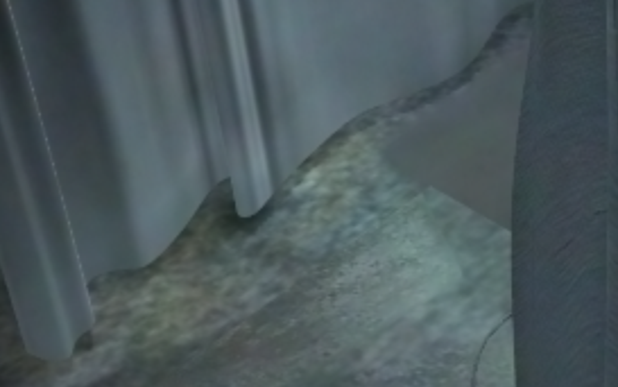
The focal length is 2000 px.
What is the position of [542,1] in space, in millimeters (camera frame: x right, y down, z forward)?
(206, -171, 1766)

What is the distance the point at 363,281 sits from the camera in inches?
147.65

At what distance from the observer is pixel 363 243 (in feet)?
12.577

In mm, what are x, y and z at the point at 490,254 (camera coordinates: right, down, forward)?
(342, 115, 3764)

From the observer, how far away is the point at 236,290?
3775 mm

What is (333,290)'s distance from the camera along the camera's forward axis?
3741 mm

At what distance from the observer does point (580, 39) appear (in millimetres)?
1821

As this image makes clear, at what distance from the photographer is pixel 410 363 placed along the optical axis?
3570 millimetres

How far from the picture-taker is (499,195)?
12.765 ft

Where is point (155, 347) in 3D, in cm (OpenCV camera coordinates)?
(-28.2, 28.2, 368.5)

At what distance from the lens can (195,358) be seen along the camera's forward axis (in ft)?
11.970

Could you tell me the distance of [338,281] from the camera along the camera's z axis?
375.9cm
